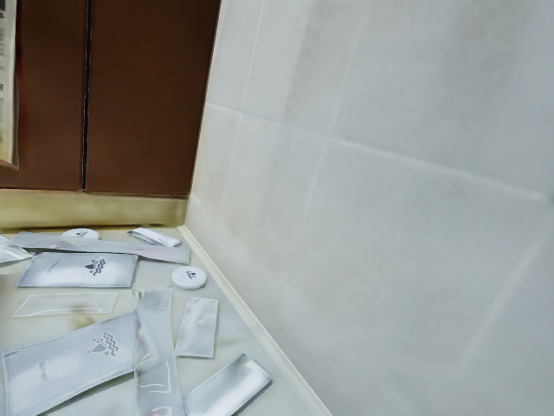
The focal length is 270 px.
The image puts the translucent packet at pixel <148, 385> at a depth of 21.2 centimetres.
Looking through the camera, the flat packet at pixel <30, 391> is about 19.1 centimetres away.
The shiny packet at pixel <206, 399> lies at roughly 21.6 centimetres from the camera.
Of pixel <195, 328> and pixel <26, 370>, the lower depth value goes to pixel <26, 370>.
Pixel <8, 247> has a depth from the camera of 32.0 centimetres.
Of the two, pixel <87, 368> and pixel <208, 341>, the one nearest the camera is pixel <87, 368>.
